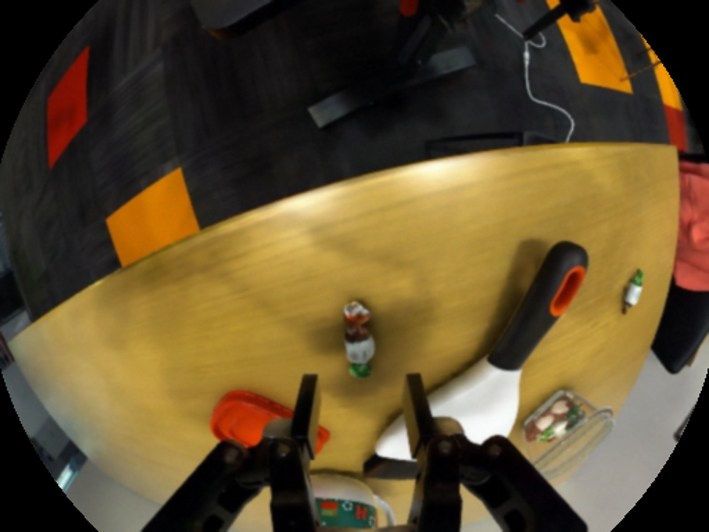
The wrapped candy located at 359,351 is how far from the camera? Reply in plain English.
That's 158 mm.
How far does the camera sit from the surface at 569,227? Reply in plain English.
That's 146 mm.
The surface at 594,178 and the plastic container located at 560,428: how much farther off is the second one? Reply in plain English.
Something like 28 mm.
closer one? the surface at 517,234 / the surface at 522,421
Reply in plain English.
Closer: the surface at 517,234
